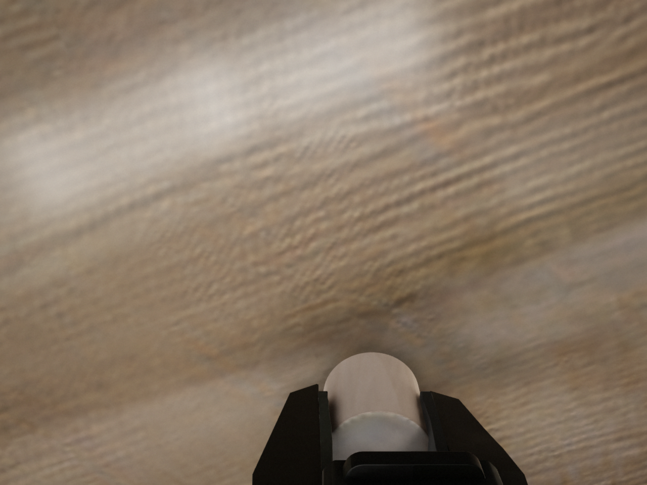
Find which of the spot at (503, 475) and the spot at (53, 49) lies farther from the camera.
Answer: the spot at (53, 49)
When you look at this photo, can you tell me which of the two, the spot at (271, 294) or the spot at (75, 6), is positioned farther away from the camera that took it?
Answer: the spot at (271, 294)
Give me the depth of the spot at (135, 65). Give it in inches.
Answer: 6.6 inches
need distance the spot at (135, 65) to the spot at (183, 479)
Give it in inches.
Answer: 5.5 inches
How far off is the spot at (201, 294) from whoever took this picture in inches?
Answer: 7.4 inches
